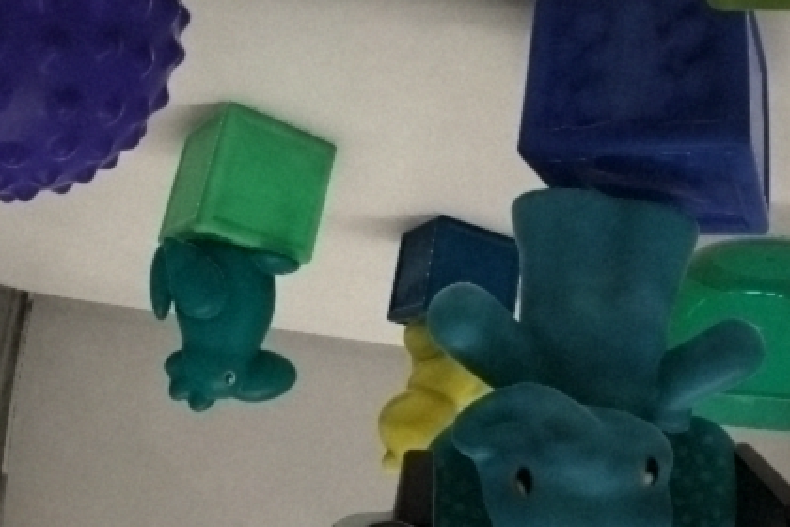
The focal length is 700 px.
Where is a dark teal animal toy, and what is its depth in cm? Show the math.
Location: (239, 320)
Edges: (225, 242), (225, 399)
Size in the image = 399 − 242 = 157 px
Actual size ≈ 6.6 cm
Distance = focal length × actual size / size in the image = 700 × 6.6 / 157 = 29.4 cm
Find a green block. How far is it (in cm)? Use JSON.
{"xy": [264, 157], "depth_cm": 27.9}
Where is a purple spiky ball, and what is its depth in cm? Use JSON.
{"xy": [76, 15], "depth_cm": 11.9}
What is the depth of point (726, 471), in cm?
14.8
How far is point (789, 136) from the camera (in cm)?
22.1
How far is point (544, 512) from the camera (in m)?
0.132
